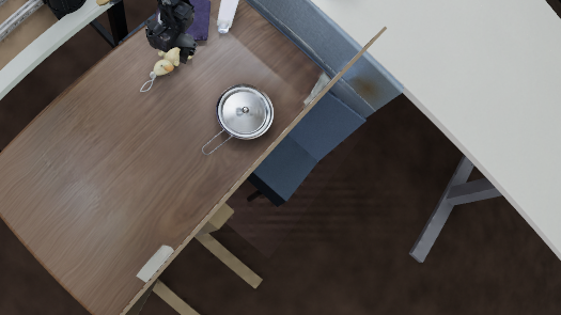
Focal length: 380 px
- Would a ruler show the silver lidded pan at column 252, row 107 as wider than 5 centimetres?
- yes
